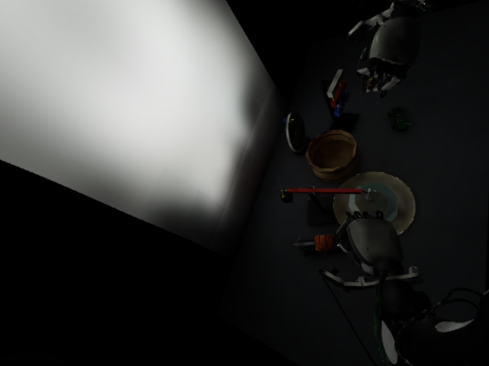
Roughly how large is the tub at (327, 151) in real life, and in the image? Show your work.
Real span ≈ 16.1 cm
Opposite edges: (323, 132), (343, 179)
Span in the image = sqrt((343 - 323)^2 + (179 - 132)^2) = 51 px
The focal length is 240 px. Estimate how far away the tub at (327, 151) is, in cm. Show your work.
Depth = focal length * real span / span in the image = 240 * 16.1 / 51 = 75.8 cm
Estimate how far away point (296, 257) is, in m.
0.720
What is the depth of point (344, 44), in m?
1.018
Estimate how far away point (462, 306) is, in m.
0.500
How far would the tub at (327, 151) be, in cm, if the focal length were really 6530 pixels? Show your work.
Depth = focal length * real span / span in the image = 6530 * 16.1 / 51 = 2061.4 cm
